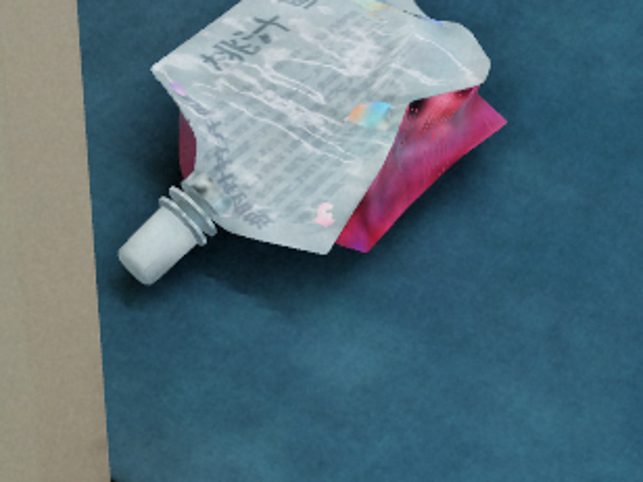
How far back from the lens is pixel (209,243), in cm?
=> 112.7
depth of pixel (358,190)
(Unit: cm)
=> 110.6
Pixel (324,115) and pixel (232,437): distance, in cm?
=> 10.9
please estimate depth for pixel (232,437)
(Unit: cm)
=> 108.7
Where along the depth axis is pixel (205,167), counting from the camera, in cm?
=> 111.5
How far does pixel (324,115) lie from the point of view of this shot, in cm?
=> 112.3
